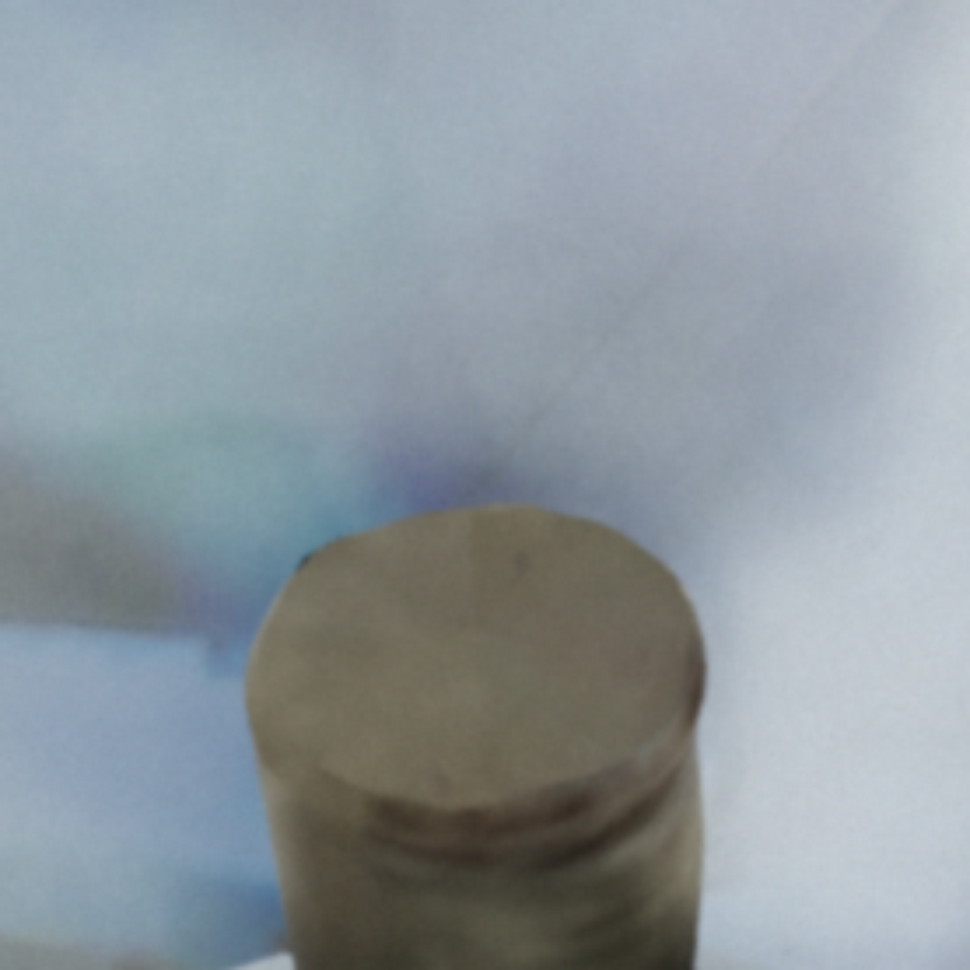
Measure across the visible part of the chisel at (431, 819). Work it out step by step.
Physical span ~ 2.9 cm
Endpoints: (267, 819), (702, 819)
Span in the image = 702 - 267 = 435 px
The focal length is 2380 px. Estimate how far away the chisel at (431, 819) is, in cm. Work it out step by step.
Distance = focal length * physical span / span in the image = 2380 * 2.9 / 435 = 15.9 cm
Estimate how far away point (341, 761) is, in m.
0.147
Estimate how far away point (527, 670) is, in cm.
15.2
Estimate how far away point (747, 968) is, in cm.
17.4
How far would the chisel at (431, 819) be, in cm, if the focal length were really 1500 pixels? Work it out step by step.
Distance = focal length * physical span / span in the image = 1500 * 2.9 / 435 = 10.0 cm
